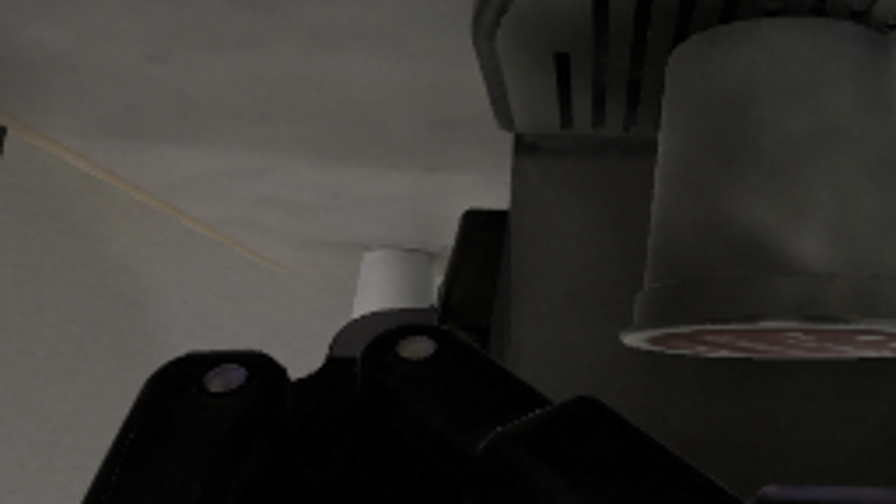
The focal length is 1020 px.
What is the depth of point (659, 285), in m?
0.14
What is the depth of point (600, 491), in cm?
8.0
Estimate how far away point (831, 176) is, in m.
0.14
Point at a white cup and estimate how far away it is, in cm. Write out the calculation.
Position in the image: (813, 138)
Endpoints: (796, 18), (796, 356)
Span in pixels = 356 - 18 = 338 px
Actual span: about 4.9 cm
Distance from the camera = focal length * actual span / span in pixels = 1020 * 4.9 / 338 = 14.8 cm
